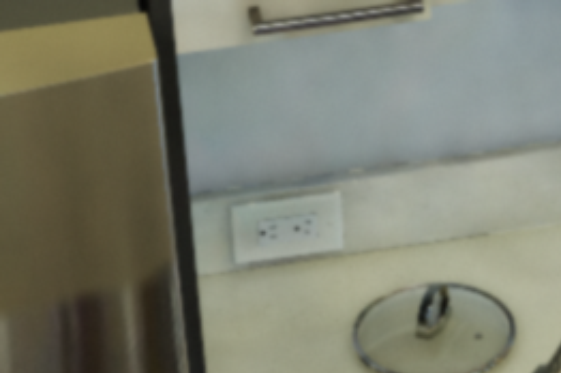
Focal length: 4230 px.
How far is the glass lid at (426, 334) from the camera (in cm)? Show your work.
Actual size ≈ 18.1 cm
Endpoints: (351, 334), (516, 334)
Size in the image = 516 - 351 = 165 px
Depth = focal length × actual size / size in the image = 4230 × 18.1 / 165 = 464.0 cm
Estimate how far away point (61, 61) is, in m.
3.556
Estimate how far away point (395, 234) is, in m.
4.758
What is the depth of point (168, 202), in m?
3.646
